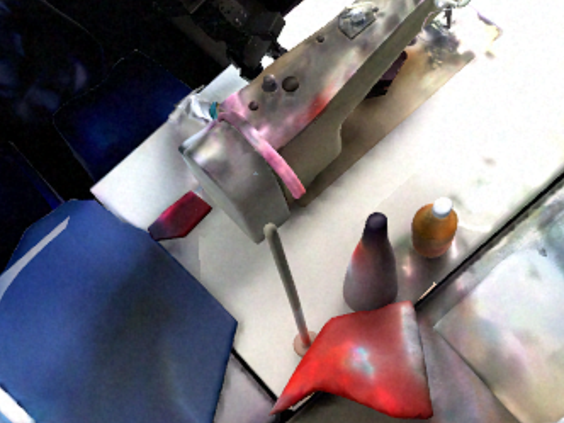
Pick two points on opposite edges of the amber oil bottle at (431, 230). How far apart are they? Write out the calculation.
Physical size ≈ 7.1 cm
Endpoints: (411, 226), (453, 236)
Size in pixels = √((453 - 411)² + (236 - 226)²) = 43 px
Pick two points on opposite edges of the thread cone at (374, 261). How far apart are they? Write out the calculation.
Physical size ≈ 7.8 cm
Endpoints: (348, 264), (395, 259)
Size in pixels = √((395 - 348)² + (264 - 259)²) = 47 px
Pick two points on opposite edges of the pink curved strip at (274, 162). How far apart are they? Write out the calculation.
Physical size ≈ 20.0 cm
Endpoints: (223, 112), (305, 192)
Size in pixels = √((305 - 223)² + (192 - 112)²) = 115 px
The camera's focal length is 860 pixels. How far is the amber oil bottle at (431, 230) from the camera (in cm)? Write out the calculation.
Depth = focal length × physical size / size in pixels = 860 × 7.1 / 43 = 142.0 cm
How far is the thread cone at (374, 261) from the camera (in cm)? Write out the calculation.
Depth = focal length × physical size / size in pixels = 860 × 7.8 / 47 = 142.7 cm
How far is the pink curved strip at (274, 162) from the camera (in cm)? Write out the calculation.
Depth = focal length × physical size / size in pixels = 860 × 20.0 / 115 = 149.6 cm
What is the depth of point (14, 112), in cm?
212.2
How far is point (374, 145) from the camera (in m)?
1.685
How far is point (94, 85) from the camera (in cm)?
213.6
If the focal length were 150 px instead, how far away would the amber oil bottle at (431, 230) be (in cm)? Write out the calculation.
Depth = focal length × physical size / size in pixels = 150 × 7.1 / 43 = 24.8 cm
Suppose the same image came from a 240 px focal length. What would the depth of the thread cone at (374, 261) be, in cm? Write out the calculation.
Depth = focal length × physical size / size in pixels = 240 × 7.8 / 47 = 39.8 cm
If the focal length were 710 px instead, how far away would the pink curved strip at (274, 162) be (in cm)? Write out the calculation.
Depth = focal length × physical size / size in pixels = 710 × 20.0 / 115 = 123.5 cm
